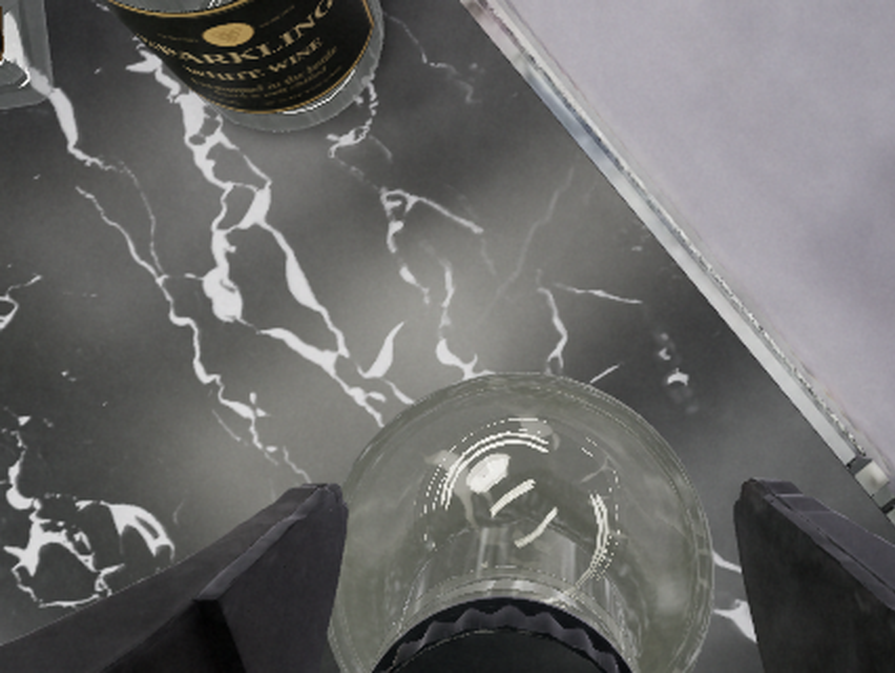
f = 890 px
### gripper has to go right for pixel (480, 205)? Return JSON.
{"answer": false}

### Robot, is pixel (160, 434) under 43 centimetres from your finger tips? Return JSON.
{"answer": true}

### Distance between end-effector fingertips and pixel (118, 11) in centimeters? Return JSON.
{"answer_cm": 19.8}

### how far ahead along the gripper direction is pixel (480, 205)
Measure in centimeters. Return JSON.
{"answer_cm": 19.4}

